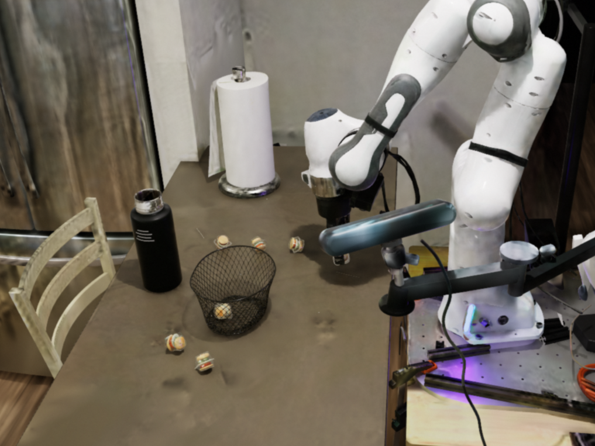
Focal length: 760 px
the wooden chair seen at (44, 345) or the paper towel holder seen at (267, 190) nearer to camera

the wooden chair

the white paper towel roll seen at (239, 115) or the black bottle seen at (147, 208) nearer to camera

the black bottle

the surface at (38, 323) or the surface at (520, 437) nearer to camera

the surface at (520, 437)

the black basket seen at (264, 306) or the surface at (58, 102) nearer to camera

the black basket seen at (264, 306)

